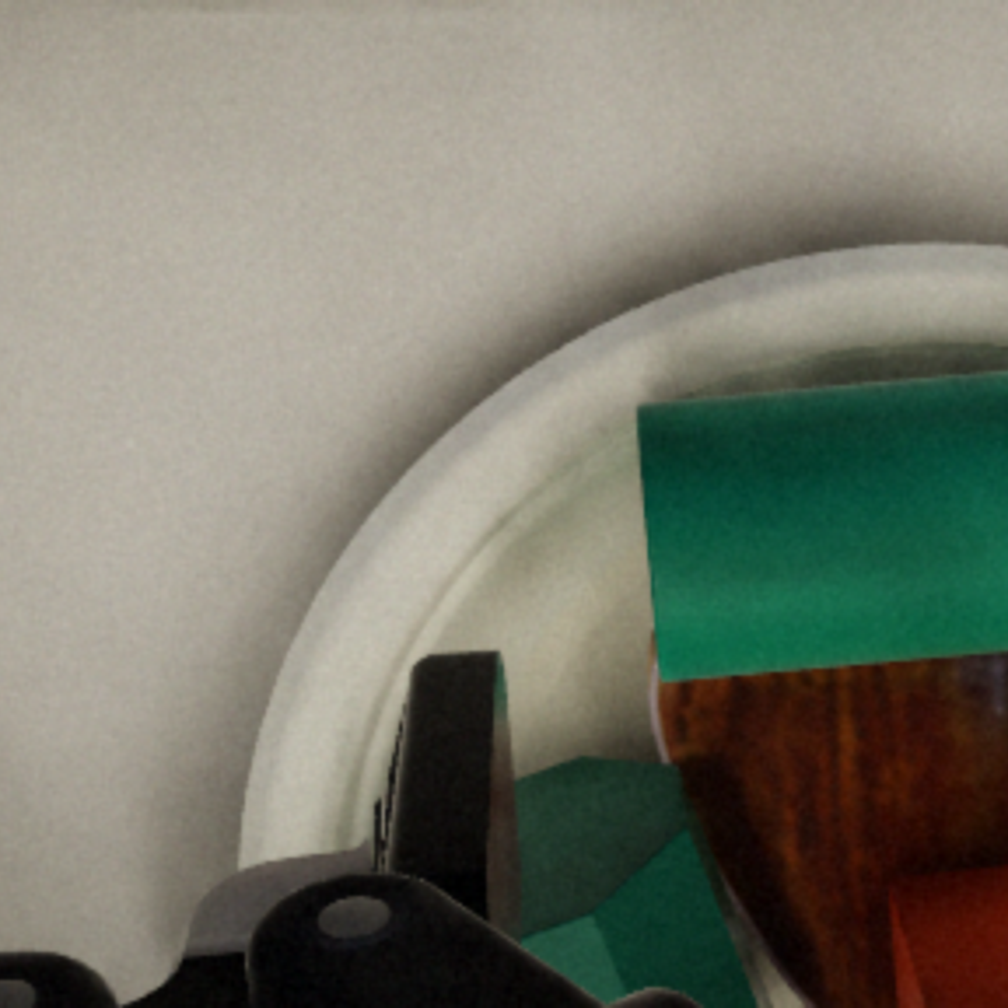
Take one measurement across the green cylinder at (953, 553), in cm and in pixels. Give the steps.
Actual size ≈ 2.8 cm
Endpoints: (938, 378), (962, 653)
Apparent size = √((962 − 938)² + (653 − 378)²) = 276 px
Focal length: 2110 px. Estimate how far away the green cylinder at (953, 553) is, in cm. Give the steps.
Distance = focal length × actual size ÷ apparent size = 2110 × 2.8 ÷ 276 = 21.4 cm
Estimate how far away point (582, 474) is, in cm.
23.0
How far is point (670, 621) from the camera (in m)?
0.209
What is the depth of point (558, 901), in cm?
21.7
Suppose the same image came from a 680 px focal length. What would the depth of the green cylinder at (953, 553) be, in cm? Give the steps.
Distance = focal length × actual size ÷ apparent size = 680 × 2.8 ÷ 276 = 6.9 cm
